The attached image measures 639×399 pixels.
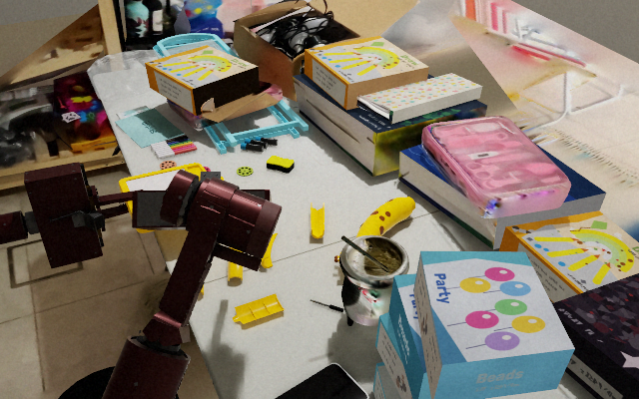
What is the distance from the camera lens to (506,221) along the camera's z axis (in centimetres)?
94.4

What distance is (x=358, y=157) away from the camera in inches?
45.99

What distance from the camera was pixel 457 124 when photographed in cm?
108.4

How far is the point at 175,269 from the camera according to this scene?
504 millimetres

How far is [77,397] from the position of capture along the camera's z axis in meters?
1.087

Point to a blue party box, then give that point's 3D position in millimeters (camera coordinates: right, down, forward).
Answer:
(481, 311), at (156, 108, 541)

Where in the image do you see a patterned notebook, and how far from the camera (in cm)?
(444, 95), 116.8 cm

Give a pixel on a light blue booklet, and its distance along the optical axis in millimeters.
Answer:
[154,133], 1258 millimeters

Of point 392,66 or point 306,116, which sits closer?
point 392,66

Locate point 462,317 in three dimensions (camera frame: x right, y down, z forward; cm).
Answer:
(13.6, 11.2, 53.4)

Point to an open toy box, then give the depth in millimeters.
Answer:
(187, 79), 1213 millimeters

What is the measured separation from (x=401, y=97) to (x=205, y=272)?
74.7 centimetres

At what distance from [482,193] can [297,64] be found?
593 mm

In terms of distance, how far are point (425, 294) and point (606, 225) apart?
529mm

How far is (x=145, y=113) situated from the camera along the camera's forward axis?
4.357 feet

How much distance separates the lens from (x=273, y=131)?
4.132 feet

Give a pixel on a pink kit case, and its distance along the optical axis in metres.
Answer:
(524, 182), 0.932 metres

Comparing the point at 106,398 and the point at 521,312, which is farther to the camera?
the point at 521,312

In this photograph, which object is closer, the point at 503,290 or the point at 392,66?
the point at 503,290

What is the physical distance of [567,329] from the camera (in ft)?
2.429

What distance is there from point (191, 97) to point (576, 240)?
79.4 centimetres

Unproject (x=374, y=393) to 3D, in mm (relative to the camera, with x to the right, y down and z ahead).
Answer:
(71, 249, 724)
